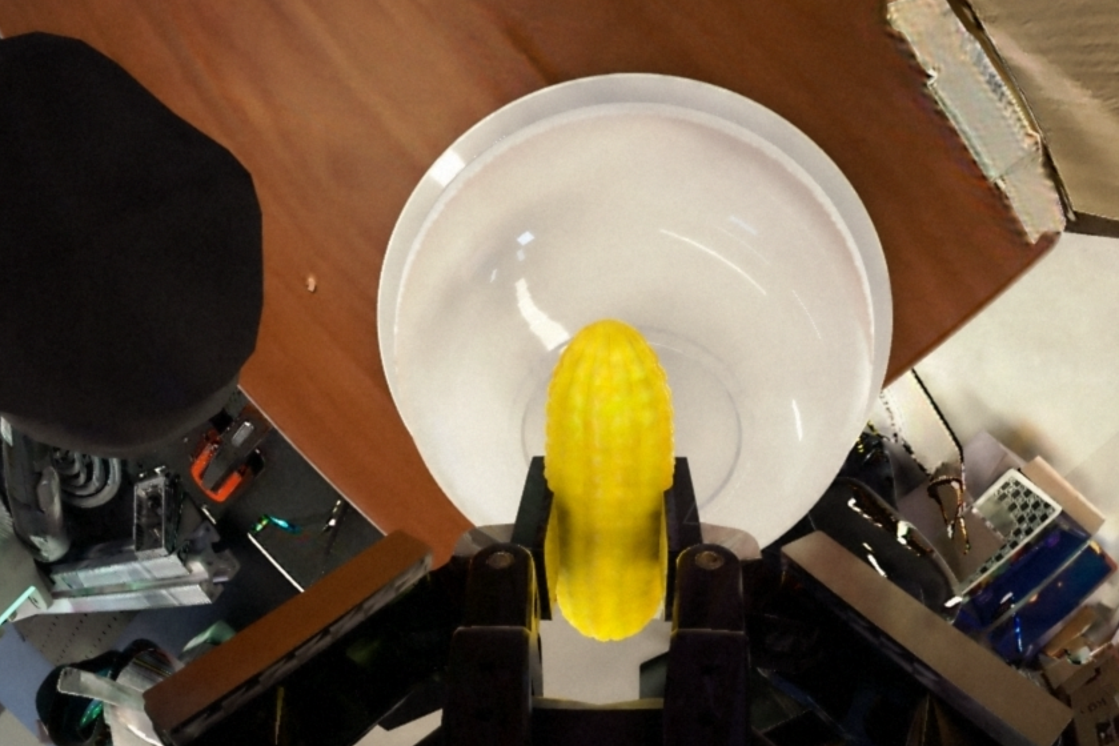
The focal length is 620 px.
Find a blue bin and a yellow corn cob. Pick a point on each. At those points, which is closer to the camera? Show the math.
Blue bin: pixel (999, 580), depth ~ 109.9 cm
Yellow corn cob: pixel (604, 536), depth ~ 12.9 cm
Comparison: 12.9 < 109.9
Answer: yellow corn cob
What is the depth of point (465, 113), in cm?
21.5
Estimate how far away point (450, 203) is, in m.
0.197
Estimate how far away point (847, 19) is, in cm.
20.1
